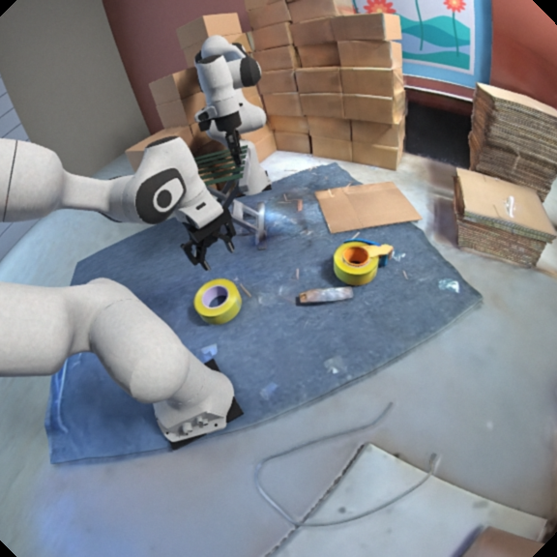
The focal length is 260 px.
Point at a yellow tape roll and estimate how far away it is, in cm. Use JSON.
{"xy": [205, 298], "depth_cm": 76.2}
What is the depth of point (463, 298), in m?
0.625
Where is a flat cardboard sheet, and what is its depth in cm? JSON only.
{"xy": [375, 200], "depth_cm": 96.8}
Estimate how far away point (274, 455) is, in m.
0.487
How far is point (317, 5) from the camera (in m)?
0.702
